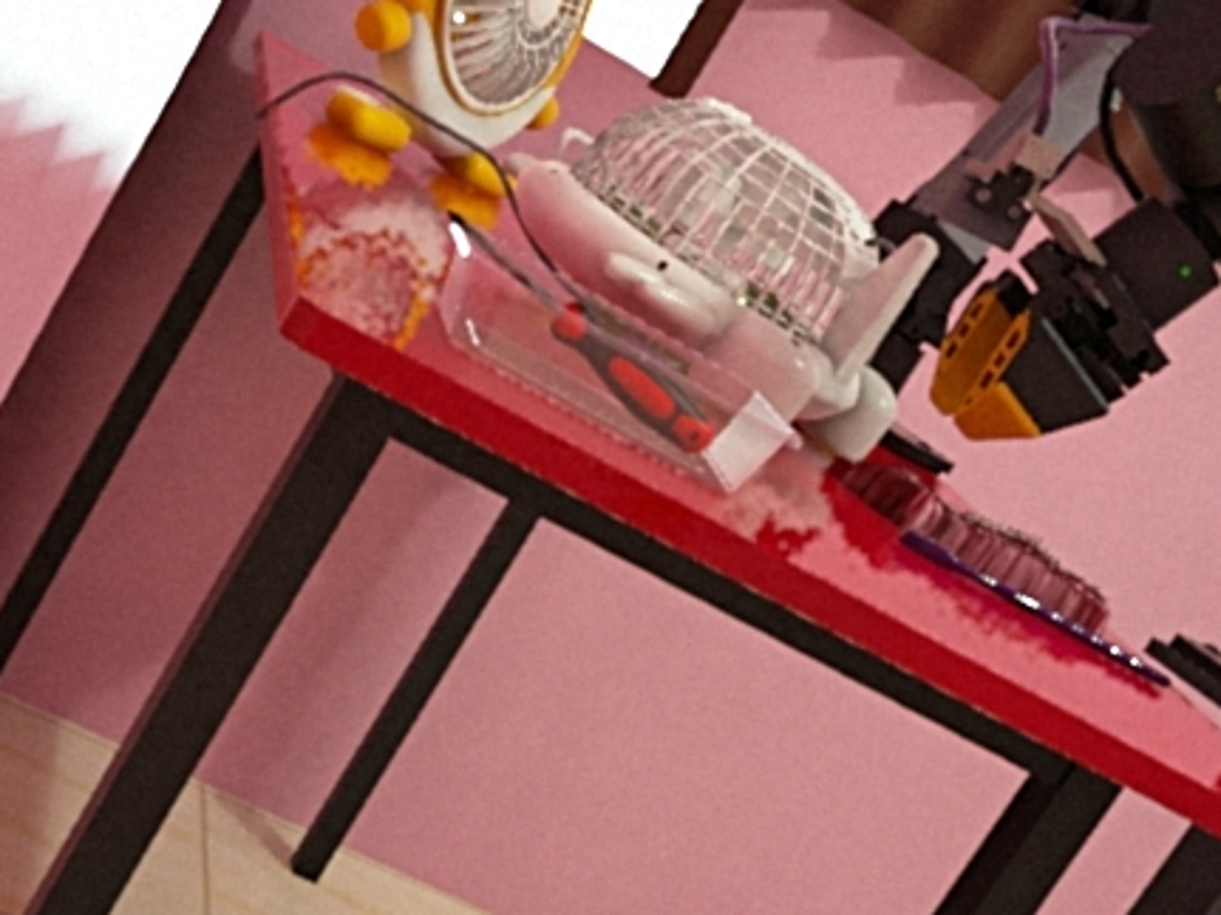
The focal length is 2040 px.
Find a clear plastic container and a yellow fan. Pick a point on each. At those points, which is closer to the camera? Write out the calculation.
Clear plastic container: at (661, 406), depth ≈ 88.6 cm
Yellow fan: at (522, 21), depth ≈ 148.1 cm
Comparison: 88.6 < 148.1
Closer to the camera: clear plastic container
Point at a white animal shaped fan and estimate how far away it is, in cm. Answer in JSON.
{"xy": [791, 219], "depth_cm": 122.6}
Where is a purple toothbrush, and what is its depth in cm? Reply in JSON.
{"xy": [1060, 621], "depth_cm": 110.2}
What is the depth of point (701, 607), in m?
2.185
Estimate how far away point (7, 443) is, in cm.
202.1
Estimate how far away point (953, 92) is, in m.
2.048
